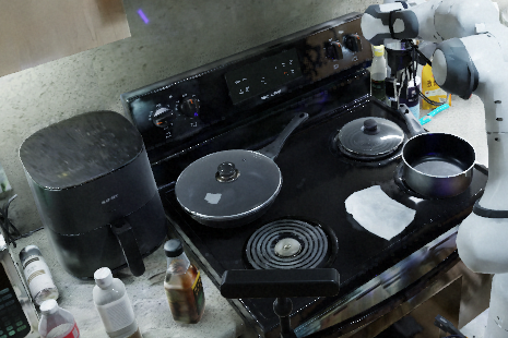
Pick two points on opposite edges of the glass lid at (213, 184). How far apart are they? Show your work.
Actual span ≈ 26.5 cm
Opposite edges: (176, 184), (280, 184)
Span in pixels = 280 − 176 = 104 px
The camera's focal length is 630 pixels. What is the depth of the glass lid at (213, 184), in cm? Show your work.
Depth = focal length × actual span / span in pixels = 630 × 26.5 / 104 = 160.5 cm
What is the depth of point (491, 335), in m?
1.23
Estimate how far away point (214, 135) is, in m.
1.74
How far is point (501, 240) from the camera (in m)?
1.06
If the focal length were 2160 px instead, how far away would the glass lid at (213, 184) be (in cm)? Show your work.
Depth = focal length × actual span / span in pixels = 2160 × 26.5 / 104 = 550.4 cm
